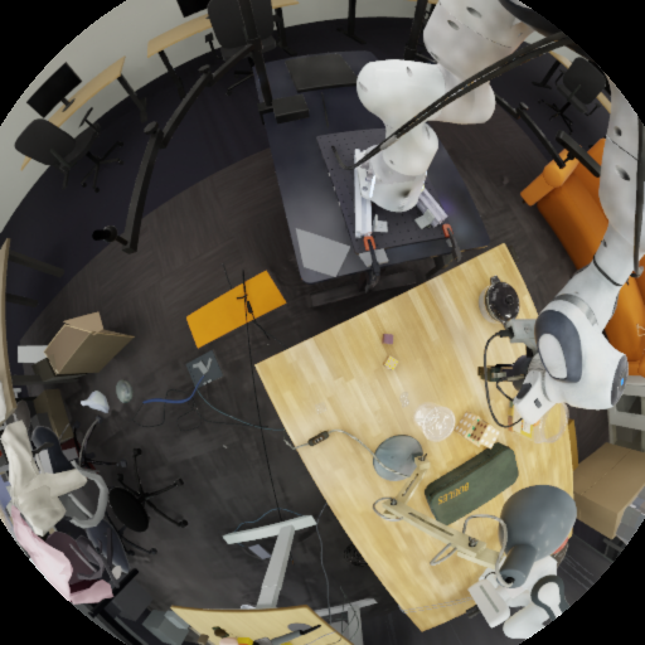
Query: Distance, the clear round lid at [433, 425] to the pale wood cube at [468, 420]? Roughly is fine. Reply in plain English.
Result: Approximately 0.16 m.
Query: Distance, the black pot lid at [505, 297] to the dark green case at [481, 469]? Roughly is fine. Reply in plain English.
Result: Approximately 0.51 m.
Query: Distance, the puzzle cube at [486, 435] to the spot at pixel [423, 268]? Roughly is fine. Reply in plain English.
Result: Approximately 1.13 m.
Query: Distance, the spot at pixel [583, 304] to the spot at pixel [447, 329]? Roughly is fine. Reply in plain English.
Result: Approximately 0.48 m.
